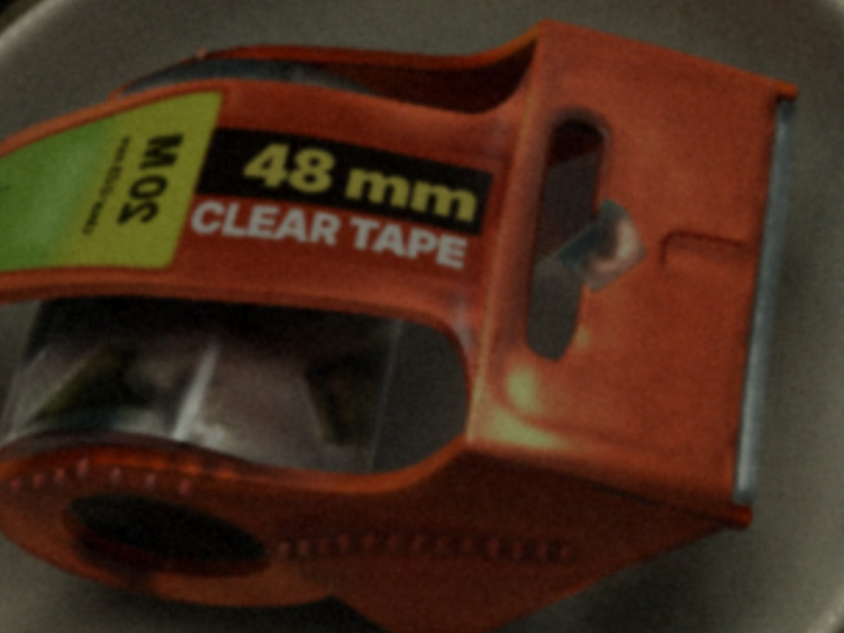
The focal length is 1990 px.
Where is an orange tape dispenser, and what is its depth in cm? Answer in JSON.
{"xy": [440, 306], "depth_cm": 21.0}
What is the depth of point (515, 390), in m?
0.207
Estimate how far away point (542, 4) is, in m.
0.280
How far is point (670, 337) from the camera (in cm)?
21.5
